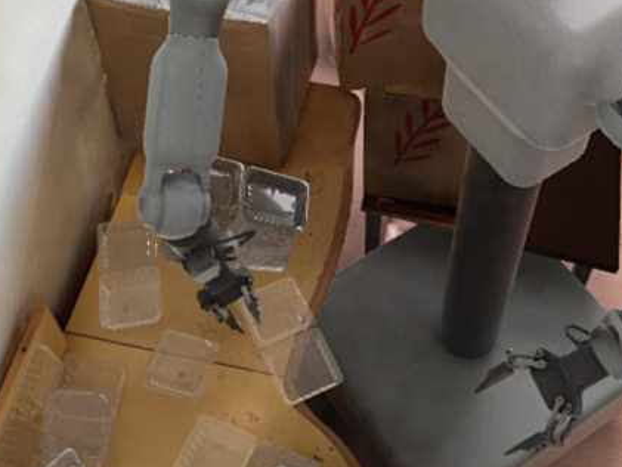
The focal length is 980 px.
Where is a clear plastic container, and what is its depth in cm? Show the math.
Location: (312, 367)
Edge pixels: (265, 286), (315, 394)
Apparent span = √((315 − 265)² + (394 − 286)²) = 119 px
Actual span ≈ 19.8 cm
Depth = focal length × actual span ÷ apparent span = 980 × 19.8 ÷ 119 = 163.1 cm
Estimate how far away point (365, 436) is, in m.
2.100
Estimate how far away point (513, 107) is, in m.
1.318
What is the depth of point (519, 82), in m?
1.275
